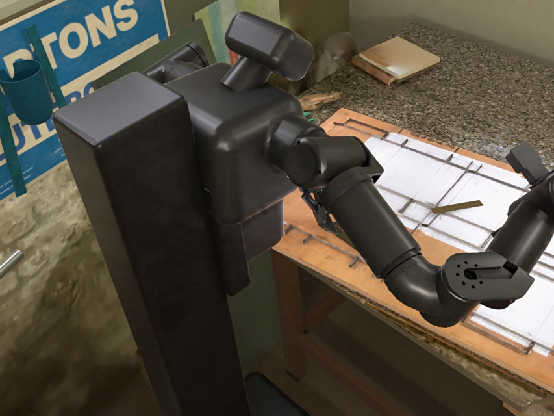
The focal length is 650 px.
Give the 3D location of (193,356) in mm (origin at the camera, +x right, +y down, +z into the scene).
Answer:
(-177, 314, 1369)

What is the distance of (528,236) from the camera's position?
1052 mm

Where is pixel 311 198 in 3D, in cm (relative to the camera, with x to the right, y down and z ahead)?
(8.1, -2.2, 154.4)

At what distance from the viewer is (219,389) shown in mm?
1505

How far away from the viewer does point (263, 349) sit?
2.58 m

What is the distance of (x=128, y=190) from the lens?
3.393 ft

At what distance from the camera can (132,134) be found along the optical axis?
0.99 metres

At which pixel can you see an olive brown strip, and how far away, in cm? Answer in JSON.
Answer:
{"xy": [438, 210], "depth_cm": 162.7}

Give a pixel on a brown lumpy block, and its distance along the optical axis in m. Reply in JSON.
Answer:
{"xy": [305, 102], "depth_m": 2.036}

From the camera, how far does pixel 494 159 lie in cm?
177.1

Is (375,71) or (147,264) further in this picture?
(375,71)

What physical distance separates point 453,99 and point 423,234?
2.058ft

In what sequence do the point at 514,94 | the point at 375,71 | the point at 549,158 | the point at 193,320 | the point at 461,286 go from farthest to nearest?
1. the point at 375,71
2. the point at 514,94
3. the point at 549,158
4. the point at 193,320
5. the point at 461,286

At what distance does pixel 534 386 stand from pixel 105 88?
38.48 inches

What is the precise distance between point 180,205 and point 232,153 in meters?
0.14

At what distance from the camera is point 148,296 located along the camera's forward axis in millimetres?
1186

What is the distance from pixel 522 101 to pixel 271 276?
1116mm

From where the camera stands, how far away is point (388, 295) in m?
1.45

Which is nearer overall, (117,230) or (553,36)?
(117,230)
